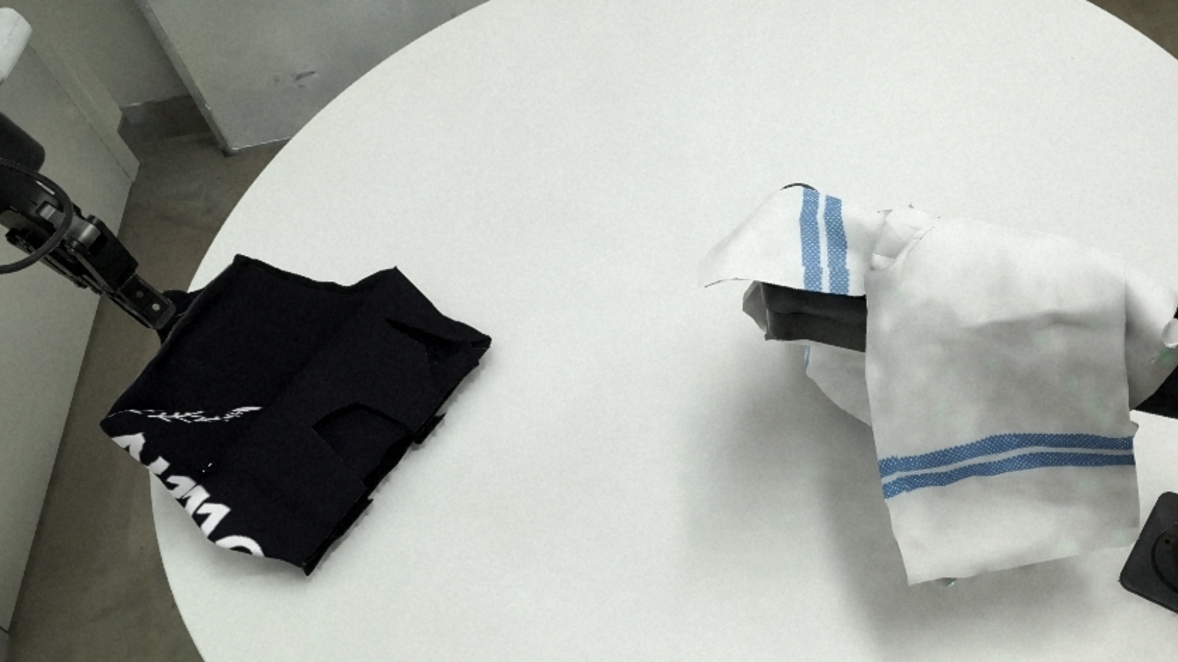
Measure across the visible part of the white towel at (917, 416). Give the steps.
True span ≈ 17.4 cm
Edge pixels: (892, 530), (963, 218)
Apparent span = √((963 − 892)² + (530 − 218)²) = 320 px
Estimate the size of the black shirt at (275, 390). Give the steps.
True span ≈ 20.6 cm
Edge pixels: (186, 509), (358, 281)
Apparent span = √((358 − 186)² + (509 − 281)²) = 286 px
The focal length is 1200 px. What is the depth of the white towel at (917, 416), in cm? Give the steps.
Distance = focal length × true span / apparent span = 1200 × 17.4 / 320 = 65.2 cm
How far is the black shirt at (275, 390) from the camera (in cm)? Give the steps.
Distance = focal length × true span / apparent span = 1200 × 20.6 / 286 = 86.4 cm
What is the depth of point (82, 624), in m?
1.71
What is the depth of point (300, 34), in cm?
204.7
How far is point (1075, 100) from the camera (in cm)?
98.6
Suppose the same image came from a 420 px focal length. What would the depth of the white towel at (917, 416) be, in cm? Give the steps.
Distance = focal length × true span / apparent span = 420 × 17.4 / 320 = 22.8 cm
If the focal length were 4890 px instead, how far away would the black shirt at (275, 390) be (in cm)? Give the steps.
Distance = focal length × true span / apparent span = 4890 × 20.6 / 286 = 352.2 cm
